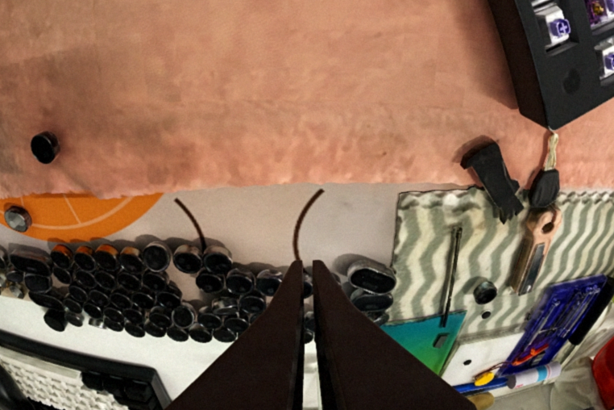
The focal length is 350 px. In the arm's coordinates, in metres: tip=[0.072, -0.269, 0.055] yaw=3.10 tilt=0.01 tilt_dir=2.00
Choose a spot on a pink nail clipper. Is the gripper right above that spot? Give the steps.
Pink nail clipper: pixel (536, 247)
Spot straight below the gripper: (303, 184)
Gap right in the image: about 0.144 m
Gap up in the image: about -0.043 m
Image right, in the arm's axes = (cos(yaw), sin(yaw)) = (cos(3.10), sin(3.10)) = (-0.999, 0.042)
Image up, in the arm's axes = (-sin(yaw), cos(yaw)) = (-0.042, -0.999)
Move = gap right * image right + gap up * image up = 0.144 * (-0.999, 0.042) + (-0.043) * (-0.042, -0.999) = (-0.142, 0.049) m
New position = tip + move = (0.072, -0.269) + (-0.142, 0.049) = (-0.070, -0.220) m
Length of the move = sqrt((-0.142)^2 + 0.049^2) = 0.150 m
Lined up (within 0.02 m)? 0.150 >= 0.02, so no
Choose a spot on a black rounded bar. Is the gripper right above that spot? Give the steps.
Black rounded bar: pixel (595, 312)
Spot straight below the gripper: (303, 184)
Gap right in the image: about 0.263 m
Gap up in the image: about -0.132 m
Image right, in the arm's axes = (cos(yaw), sin(yaw)) = (cos(3.10), sin(3.10)) = (-0.999, 0.042)
Image up, in the arm's axes = (-sin(yaw), cos(yaw)) = (-0.042, -0.999)
Move = gap right * image right + gap up * image up = 0.263 * (-0.999, 0.042) + (-0.132) * (-0.042, -0.999) = (-0.257, 0.143) m
New position = tip + move = (0.072, -0.269) + (-0.257, 0.143) = (-0.185, -0.126) m
Length of the move = sqrt((-0.257)^2 + 0.143^2) = 0.294 m
Lined up (within 0.02 m)? 0.294 >= 0.02, so no
